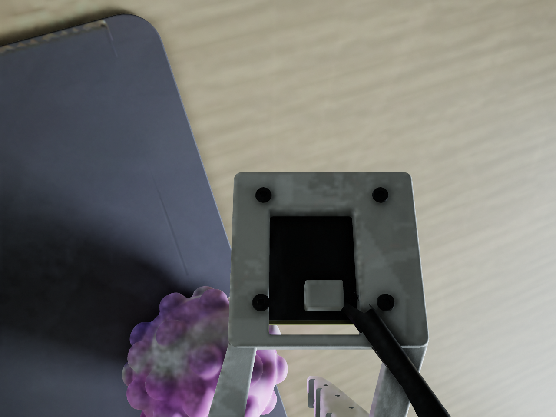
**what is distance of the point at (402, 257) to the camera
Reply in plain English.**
The point at (402, 257) sits about 122 mm away.

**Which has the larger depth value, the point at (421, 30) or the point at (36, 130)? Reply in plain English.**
Probably the point at (421, 30).

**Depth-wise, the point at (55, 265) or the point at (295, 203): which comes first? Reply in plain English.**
The point at (295, 203) is in front.

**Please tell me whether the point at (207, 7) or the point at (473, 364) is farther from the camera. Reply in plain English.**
The point at (473, 364).

